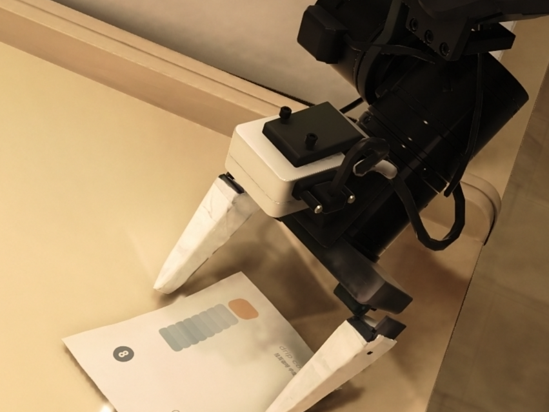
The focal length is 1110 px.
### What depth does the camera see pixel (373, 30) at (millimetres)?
590

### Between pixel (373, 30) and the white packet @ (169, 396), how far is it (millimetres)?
219

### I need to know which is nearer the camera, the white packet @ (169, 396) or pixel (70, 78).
white packet @ (169, 396)

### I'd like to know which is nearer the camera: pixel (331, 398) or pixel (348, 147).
pixel (348, 147)

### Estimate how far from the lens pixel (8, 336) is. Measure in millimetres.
590

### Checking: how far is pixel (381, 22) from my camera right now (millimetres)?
590

